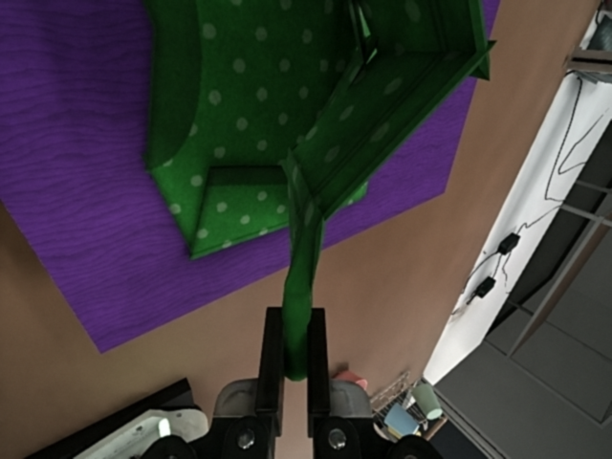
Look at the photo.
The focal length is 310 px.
| farther item, the spot at pixel [467, 200] vs the power brick at [506, 242] | the power brick at [506, 242] |
| farther item, the spot at pixel [273, 301] vs the cup rack at [407, 383] | the cup rack at [407, 383] |
| farther item, the green cup at [426, 397] vs the spot at pixel [288, 28] | the green cup at [426, 397] |
| farther item, the spot at pixel [270, 199] vs the blue cup at [405, 421] | the blue cup at [405, 421] |
